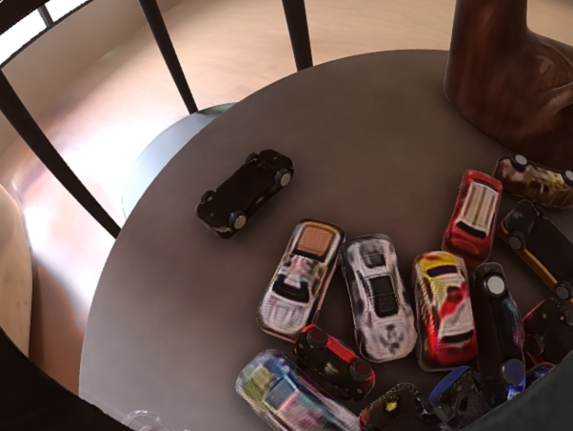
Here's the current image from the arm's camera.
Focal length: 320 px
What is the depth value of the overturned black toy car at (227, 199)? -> Around 193 millimetres.
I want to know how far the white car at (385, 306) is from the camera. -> Around 139 millimetres.
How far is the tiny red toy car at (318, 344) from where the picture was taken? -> Around 131 millimetres.
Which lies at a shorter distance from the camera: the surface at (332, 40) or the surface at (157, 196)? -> The surface at (157, 196).
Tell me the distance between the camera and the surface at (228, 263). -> Around 188 millimetres.
